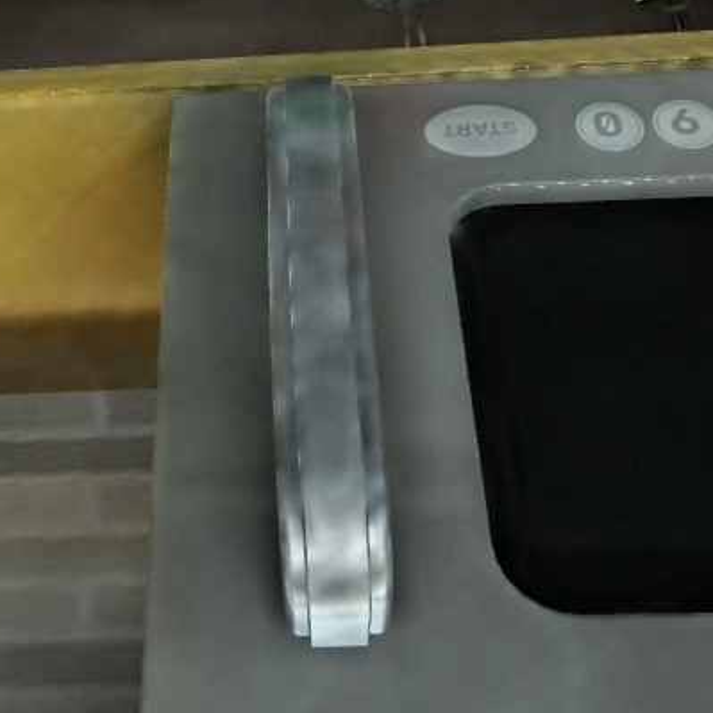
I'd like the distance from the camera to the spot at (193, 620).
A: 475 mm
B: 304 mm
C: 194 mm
C: 194 mm
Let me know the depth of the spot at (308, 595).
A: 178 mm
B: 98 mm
A: 178 mm
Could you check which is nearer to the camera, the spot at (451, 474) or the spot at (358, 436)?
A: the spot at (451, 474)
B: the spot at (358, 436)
B: the spot at (358, 436)
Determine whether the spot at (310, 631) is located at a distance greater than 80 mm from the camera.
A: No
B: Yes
B: Yes
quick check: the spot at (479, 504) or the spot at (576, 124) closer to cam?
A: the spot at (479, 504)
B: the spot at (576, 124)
A: the spot at (479, 504)
